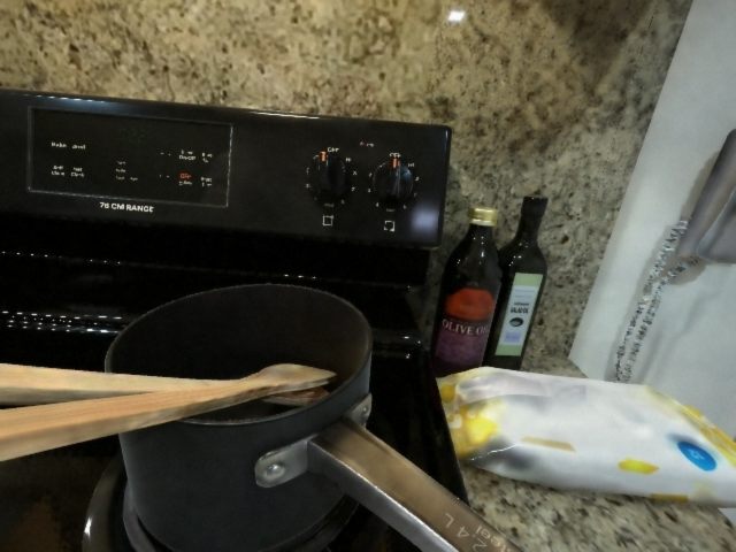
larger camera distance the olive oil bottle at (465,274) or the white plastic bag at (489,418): The olive oil bottle
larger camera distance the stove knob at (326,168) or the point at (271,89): The point at (271,89)
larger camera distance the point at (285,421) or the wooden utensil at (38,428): The point at (285,421)
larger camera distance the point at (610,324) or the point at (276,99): The point at (610,324)
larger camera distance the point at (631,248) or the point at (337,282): The point at (631,248)
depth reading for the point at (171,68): 420 millimeters
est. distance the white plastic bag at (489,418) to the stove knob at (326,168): 319 millimeters
